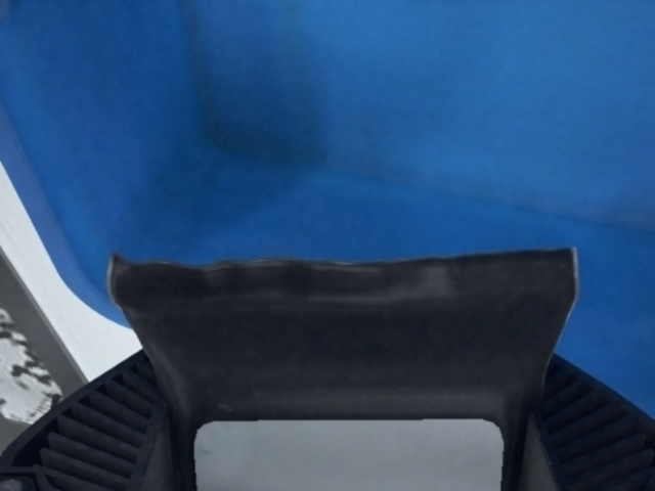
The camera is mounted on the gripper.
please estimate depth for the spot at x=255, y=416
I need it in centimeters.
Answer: 13.4 centimeters
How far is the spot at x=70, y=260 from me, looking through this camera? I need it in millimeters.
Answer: 258 millimeters
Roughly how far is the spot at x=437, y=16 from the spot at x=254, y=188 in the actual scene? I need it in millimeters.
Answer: 97 millimeters
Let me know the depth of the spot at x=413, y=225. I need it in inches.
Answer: 11.0 inches
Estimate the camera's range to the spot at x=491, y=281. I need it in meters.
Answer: 0.138 meters
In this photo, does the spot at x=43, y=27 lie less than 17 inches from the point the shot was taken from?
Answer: yep
